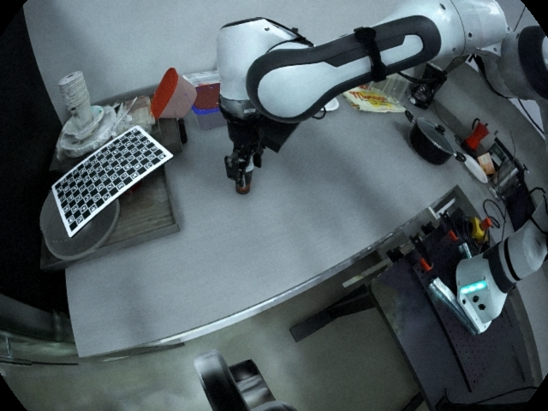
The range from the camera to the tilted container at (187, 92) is 569 mm.
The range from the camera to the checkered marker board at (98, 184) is 391 mm.
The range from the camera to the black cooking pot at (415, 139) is 822 mm.
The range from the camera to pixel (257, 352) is 1090 mm.
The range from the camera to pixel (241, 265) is 464 mm.
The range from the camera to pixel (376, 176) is 700 mm.
